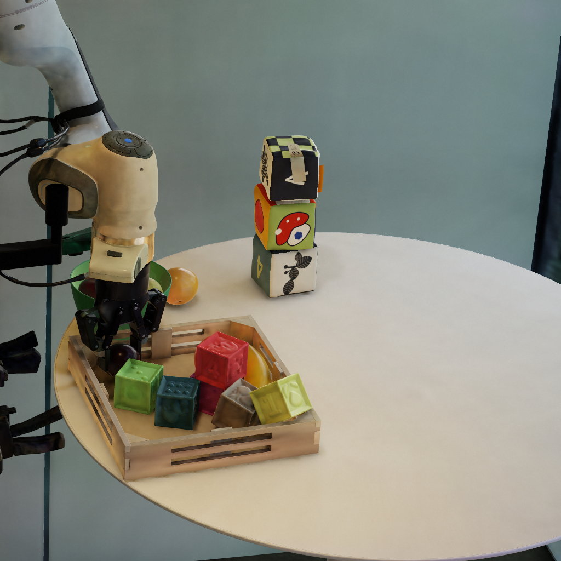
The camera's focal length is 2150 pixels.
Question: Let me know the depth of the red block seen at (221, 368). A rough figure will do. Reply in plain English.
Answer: Looks like 3.0m.

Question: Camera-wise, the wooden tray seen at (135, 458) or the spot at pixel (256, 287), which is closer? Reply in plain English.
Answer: Going with the wooden tray seen at (135, 458).

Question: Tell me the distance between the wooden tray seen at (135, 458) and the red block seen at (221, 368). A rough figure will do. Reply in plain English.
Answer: Approximately 0.2m.

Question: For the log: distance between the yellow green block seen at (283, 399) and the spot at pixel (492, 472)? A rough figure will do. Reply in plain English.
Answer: ~0.3m

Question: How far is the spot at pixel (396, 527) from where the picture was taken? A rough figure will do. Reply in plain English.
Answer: Looks like 2.8m.

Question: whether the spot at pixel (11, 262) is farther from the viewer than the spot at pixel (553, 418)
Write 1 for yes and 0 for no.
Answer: 0

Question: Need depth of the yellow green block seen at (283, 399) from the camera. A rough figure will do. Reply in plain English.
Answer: I'd say 2.9m.

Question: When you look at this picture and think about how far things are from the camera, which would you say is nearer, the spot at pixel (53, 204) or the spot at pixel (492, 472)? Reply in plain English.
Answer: The spot at pixel (53, 204) is closer to the camera.

